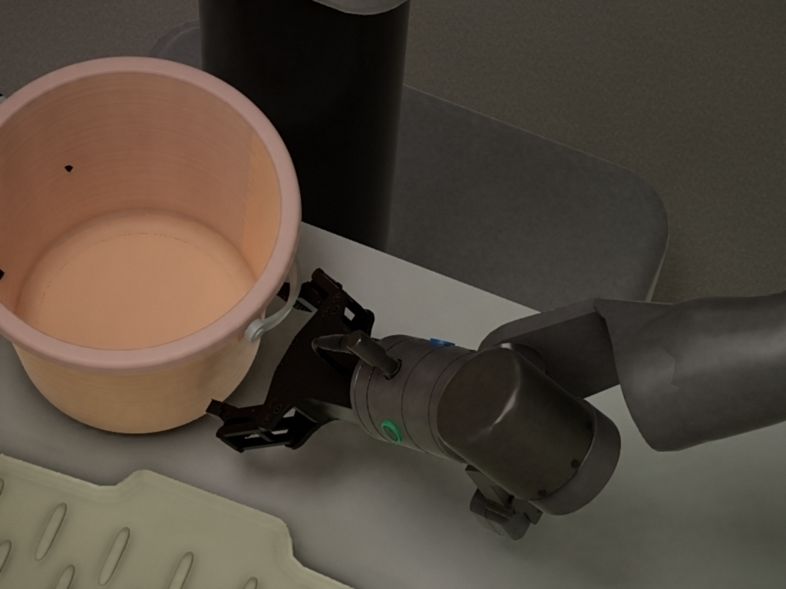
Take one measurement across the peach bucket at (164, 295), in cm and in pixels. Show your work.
True size ≈ 21.9 cm
Edge pixels: (150, 57), (150, 432)
Size in pixels = 432 − 57 = 375 px
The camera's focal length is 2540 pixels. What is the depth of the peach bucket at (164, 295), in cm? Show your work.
Depth = focal length × true size ÷ size in pixels = 2540 × 21.9 ÷ 375 = 148.3 cm
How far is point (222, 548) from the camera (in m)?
1.480
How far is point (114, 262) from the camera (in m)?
1.557
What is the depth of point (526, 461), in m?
1.224
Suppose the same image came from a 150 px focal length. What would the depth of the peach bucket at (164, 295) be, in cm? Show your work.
Depth = focal length × true size ÷ size in pixels = 150 × 21.9 ÷ 375 = 8.8 cm
